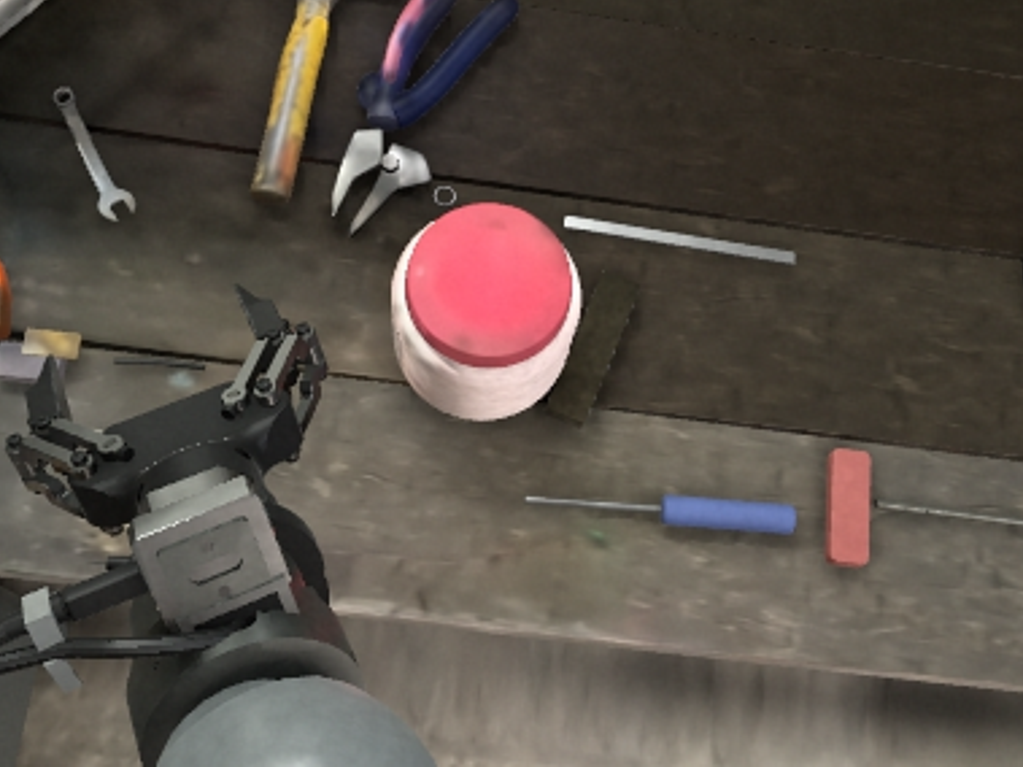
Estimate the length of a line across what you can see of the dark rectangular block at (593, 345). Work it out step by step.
Physical size ~ 10.6 cm
Edge pixels: (562, 421), (621, 278)
Size in pixels = sqrt((621 - 562)**2 + (421 - 278)**2) = 155 px
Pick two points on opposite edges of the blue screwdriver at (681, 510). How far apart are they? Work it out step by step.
Physical size ~ 17.4 cm
Edge pixels: (526, 498), (795, 519)
Size in pixels = sqrt((795 - 526)**2 + (519 - 498)**2) = 270 px
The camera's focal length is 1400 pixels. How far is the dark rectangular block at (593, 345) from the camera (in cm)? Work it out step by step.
Distance from the camera = focal length * physical size / size in pixels = 1400 * 10.6 / 155 = 95.7 cm
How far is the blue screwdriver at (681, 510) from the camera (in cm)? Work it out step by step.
Distance from the camera = focal length * physical size / size in pixels = 1400 * 17.4 / 270 = 90.2 cm
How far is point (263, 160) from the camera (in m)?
0.935
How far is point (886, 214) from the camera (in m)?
1.006
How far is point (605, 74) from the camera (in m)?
1.016
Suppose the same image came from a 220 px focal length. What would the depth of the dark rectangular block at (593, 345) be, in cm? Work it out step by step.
Distance from the camera = focal length * physical size / size in pixels = 220 * 10.6 / 155 = 15.0 cm
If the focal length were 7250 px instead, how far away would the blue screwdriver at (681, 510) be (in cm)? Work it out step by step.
Distance from the camera = focal length * physical size / size in pixels = 7250 * 17.4 / 270 = 467.2 cm
